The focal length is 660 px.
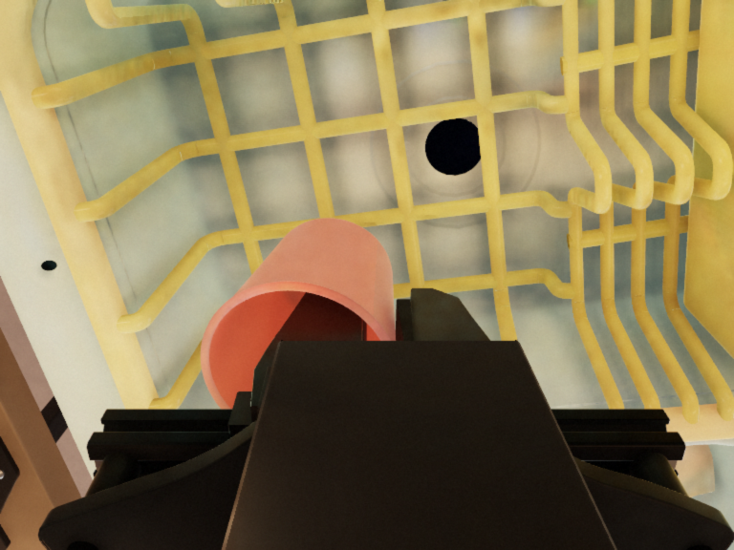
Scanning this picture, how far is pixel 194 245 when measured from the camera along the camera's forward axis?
19.5 centimetres

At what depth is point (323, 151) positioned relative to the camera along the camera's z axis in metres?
0.196

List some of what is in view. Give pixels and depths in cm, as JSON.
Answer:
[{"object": "yellow dish rack", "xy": [23, 97], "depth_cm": 13.5}]

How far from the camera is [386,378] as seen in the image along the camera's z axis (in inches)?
2.73

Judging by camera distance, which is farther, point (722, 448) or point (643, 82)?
point (722, 448)

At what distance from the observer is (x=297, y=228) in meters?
0.168

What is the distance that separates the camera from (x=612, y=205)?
176mm

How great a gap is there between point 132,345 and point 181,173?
5.7 cm

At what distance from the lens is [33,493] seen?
0.346m

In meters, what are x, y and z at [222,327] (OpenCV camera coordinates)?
(-0.032, 0.012, 0.143)

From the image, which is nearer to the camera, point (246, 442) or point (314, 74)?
point (246, 442)

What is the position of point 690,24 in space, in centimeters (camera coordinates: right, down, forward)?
(8.5, -6.6, 17.3)

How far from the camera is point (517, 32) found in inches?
6.98

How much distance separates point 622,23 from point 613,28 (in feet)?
0.070

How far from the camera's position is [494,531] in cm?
4.9

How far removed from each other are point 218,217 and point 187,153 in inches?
1.00

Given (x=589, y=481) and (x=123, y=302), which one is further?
(x=123, y=302)

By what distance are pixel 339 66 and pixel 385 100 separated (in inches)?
0.69
